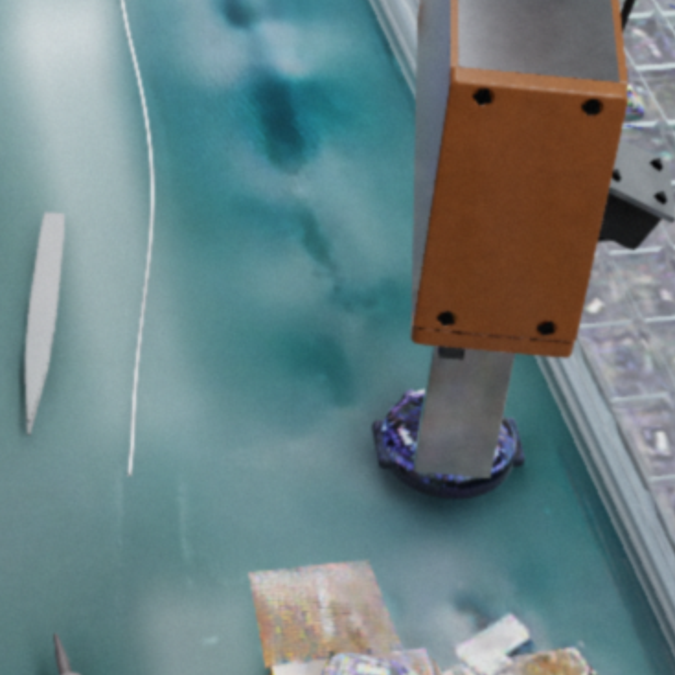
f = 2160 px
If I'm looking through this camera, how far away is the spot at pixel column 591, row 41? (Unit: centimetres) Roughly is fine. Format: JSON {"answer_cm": 54}
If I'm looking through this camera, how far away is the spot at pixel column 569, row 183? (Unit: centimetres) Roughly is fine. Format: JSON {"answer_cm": 54}
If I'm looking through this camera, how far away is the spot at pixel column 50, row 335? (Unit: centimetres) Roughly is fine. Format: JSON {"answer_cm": 74}
